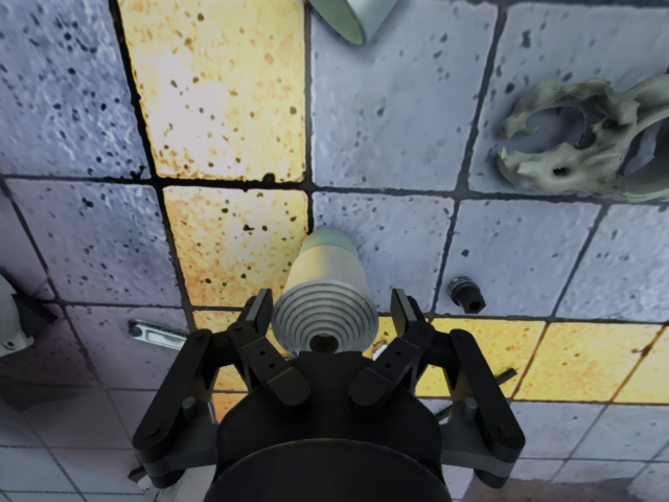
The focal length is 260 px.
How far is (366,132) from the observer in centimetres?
24.0

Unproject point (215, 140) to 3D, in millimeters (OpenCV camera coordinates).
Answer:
(-112, -104, 243)

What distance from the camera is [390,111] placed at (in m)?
0.233

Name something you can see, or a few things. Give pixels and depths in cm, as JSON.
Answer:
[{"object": "black hex fitting", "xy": [463, 290], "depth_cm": 28.7}, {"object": "silver adjustable wrench", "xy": [159, 334], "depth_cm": 33.1}, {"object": "silver disc", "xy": [293, 326], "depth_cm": 16.8}]

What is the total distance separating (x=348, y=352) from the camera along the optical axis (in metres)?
0.126

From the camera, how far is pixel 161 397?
10.3 centimetres

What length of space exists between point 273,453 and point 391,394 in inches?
2.22

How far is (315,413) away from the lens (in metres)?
0.098

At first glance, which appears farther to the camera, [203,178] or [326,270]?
[203,178]

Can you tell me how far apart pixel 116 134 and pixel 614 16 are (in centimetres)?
43.4

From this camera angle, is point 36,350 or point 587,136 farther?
point 36,350

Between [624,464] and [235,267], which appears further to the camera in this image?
[624,464]

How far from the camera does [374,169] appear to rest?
254 millimetres

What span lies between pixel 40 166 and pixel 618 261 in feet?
2.047

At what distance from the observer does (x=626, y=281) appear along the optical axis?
1.008ft

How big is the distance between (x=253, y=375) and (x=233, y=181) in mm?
197

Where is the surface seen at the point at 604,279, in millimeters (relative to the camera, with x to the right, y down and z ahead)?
(321, 34, 306)

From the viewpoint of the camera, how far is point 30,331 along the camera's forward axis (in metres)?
0.324
